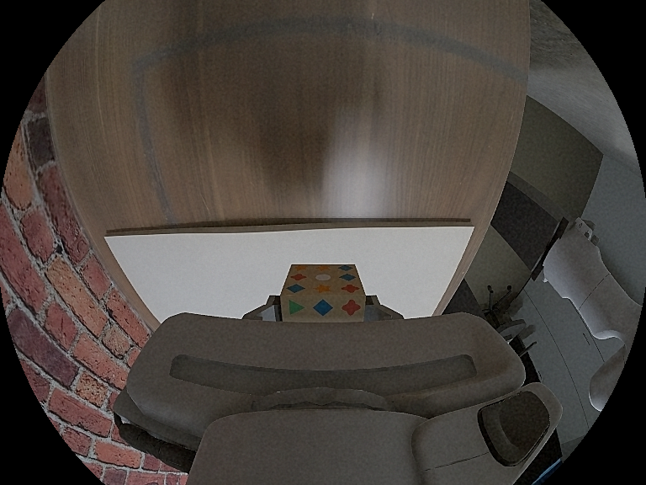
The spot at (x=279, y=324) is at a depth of 11.7 cm.
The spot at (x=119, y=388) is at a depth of 29.1 cm.
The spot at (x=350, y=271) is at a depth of 17.2 cm.
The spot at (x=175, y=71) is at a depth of 15.4 cm.
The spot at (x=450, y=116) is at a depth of 19.5 cm.
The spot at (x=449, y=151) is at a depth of 22.1 cm.
